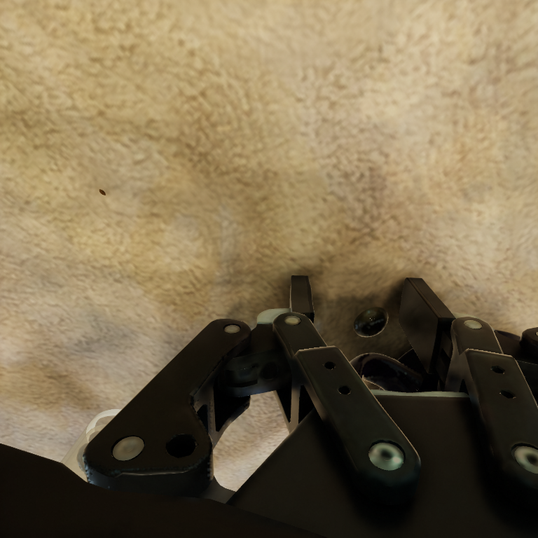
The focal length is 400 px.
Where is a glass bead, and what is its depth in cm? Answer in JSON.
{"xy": [363, 326], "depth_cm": 17.2}
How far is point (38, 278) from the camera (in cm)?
17.1
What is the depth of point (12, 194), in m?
0.15
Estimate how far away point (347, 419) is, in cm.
7.8
